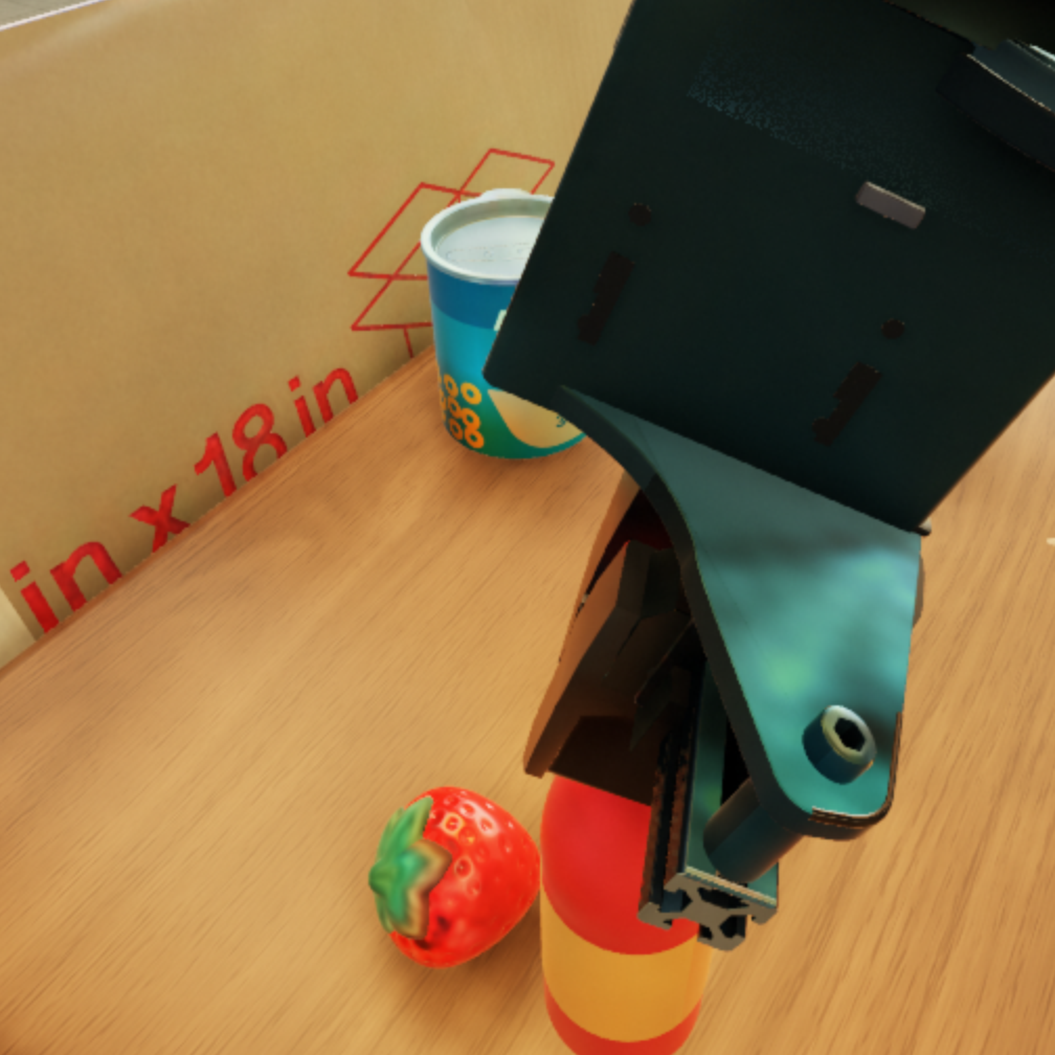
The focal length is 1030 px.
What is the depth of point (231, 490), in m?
0.387
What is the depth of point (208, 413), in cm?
37.1
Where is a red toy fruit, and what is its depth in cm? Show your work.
Position in the image: (463, 857)
Opposite edges: (399, 806), (499, 939)
Apparent span = √((499 - 399)² + (939 - 806)²) = 166 px
True span ≈ 3.8 cm
Depth = focal length × true span / apparent span = 1030 × 3.8 / 166 = 23.6 cm
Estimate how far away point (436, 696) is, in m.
0.309
